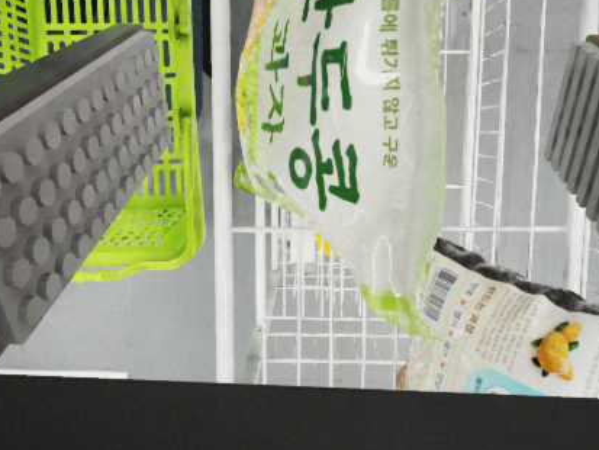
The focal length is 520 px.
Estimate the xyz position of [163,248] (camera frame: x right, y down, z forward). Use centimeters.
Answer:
(-12.8, 2.2, 50.3)

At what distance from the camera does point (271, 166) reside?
22.0 centimetres

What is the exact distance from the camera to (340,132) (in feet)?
0.609

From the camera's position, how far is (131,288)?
4.365 ft

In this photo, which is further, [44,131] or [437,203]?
[437,203]

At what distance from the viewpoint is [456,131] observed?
4.032ft

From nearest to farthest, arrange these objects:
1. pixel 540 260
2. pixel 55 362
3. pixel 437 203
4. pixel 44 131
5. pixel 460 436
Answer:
pixel 460 436 → pixel 44 131 → pixel 437 203 → pixel 540 260 → pixel 55 362

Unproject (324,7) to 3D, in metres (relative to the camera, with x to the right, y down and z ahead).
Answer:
(0.009, -0.078, 0.184)

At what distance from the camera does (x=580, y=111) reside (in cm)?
8.1

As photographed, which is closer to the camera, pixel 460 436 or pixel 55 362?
pixel 460 436

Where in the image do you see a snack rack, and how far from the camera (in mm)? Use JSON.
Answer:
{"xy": [221, 169], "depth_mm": 355}

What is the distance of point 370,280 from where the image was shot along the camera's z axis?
0.624 ft

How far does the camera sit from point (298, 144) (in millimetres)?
202

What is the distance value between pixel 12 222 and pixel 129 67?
0.116 feet

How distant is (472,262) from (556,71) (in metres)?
1.079

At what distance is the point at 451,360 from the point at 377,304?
5.34 inches

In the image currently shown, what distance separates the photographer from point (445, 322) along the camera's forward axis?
309 millimetres

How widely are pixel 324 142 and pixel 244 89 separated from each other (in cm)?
9.2
